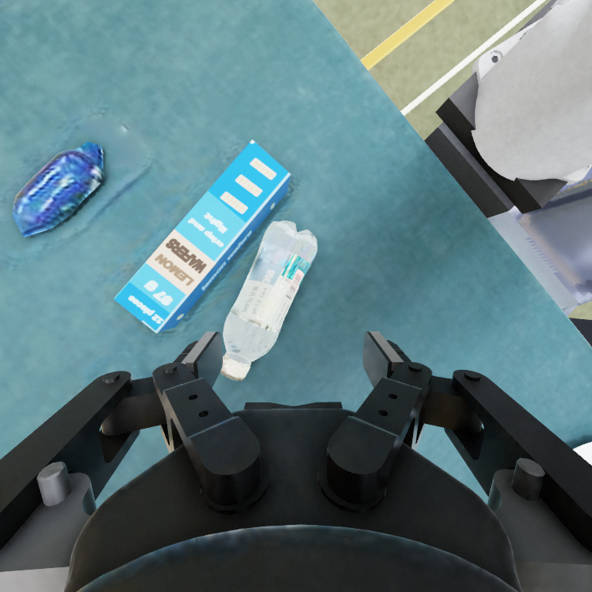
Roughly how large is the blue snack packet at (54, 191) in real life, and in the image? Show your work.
True span ≈ 12.5 cm
Opposite edges: (18, 228), (101, 146)
Apparent span = √((101 - 18)² + (228 - 146)²) = 117 px
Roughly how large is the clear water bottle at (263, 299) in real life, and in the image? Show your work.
True span ≈ 14.3 cm
Opposite edges: (236, 360), (296, 230)
Apparent span = √((296 - 236)² + (360 - 230)²) = 143 px
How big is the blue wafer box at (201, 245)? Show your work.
True span ≈ 20.7 cm
Opposite edges: (138, 319), (275, 161)
Apparent span = √((275 - 138)² + (319 - 161)²) = 209 px
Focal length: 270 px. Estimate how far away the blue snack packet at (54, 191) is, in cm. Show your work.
Distance from the camera = focal length × true span / apparent span = 270 × 12.5 / 117 = 28.8 cm
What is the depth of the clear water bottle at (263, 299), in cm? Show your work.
Distance from the camera = focal length × true span / apparent span = 270 × 14.3 / 143 = 27.0 cm
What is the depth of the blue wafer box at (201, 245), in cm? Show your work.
Distance from the camera = focal length × true span / apparent span = 270 × 20.7 / 209 = 26.7 cm
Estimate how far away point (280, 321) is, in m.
0.28
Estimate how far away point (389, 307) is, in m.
0.33
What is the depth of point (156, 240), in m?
0.31
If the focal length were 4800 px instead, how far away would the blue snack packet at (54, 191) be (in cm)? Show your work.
Distance from the camera = focal length × true span / apparent span = 4800 × 12.5 / 117 = 512.8 cm
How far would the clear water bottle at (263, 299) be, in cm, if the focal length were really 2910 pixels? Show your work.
Distance from the camera = focal length × true span / apparent span = 2910 × 14.3 / 143 = 291.0 cm
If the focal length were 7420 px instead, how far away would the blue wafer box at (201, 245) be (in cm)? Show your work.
Distance from the camera = focal length × true span / apparent span = 7420 × 20.7 / 209 = 734.9 cm
